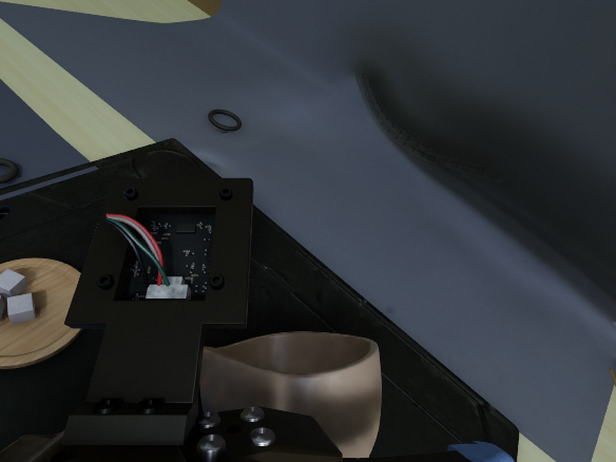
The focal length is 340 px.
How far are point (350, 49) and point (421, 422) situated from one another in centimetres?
43.7

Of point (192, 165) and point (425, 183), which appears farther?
point (425, 183)

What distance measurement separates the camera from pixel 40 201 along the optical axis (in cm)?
21.2

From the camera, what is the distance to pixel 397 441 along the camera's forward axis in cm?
21.1

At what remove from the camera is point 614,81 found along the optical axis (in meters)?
0.37

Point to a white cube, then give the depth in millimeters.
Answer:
(21,307), 157 millimeters

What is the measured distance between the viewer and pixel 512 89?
408 mm

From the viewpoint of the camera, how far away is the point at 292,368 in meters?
0.20

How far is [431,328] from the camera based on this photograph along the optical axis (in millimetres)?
291

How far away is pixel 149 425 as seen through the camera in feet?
0.21

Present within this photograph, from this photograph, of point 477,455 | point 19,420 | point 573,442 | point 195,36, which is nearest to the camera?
point 477,455

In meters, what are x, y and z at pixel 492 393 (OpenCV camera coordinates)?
(0.136, 0.121, 0.271)

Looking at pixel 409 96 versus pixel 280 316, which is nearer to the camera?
pixel 280 316

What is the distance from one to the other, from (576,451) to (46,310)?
363 mm

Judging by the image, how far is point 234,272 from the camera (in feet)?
0.29

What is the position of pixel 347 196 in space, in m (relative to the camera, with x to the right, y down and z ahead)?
(0.041, -0.037, 0.371)

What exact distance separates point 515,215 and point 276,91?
0.35 metres

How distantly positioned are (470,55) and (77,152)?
0.42m
